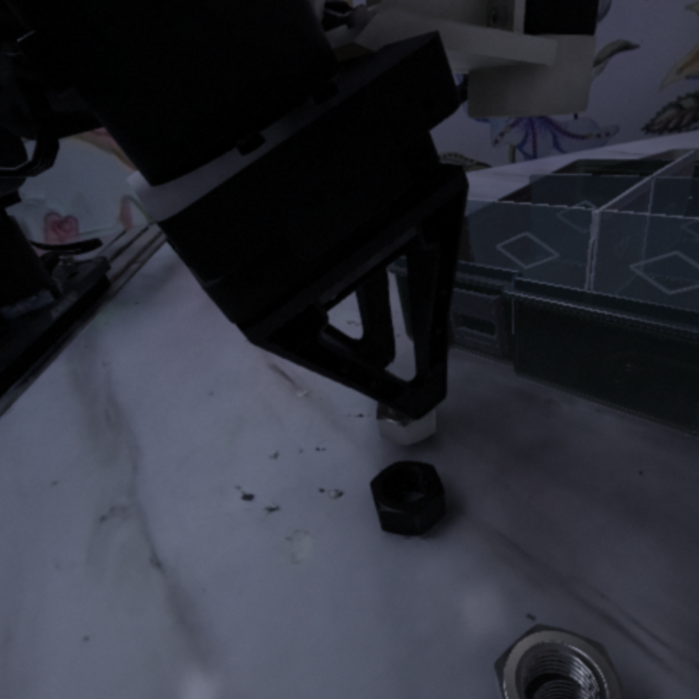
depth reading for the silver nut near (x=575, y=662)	9.3 centimeters
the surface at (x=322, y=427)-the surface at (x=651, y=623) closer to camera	the surface at (x=651, y=623)
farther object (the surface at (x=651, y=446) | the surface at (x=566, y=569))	the surface at (x=651, y=446)
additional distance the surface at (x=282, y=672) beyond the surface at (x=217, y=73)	2.3 centimeters
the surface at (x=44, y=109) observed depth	11.7 centimeters
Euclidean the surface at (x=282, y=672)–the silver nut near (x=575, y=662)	7.6 centimeters
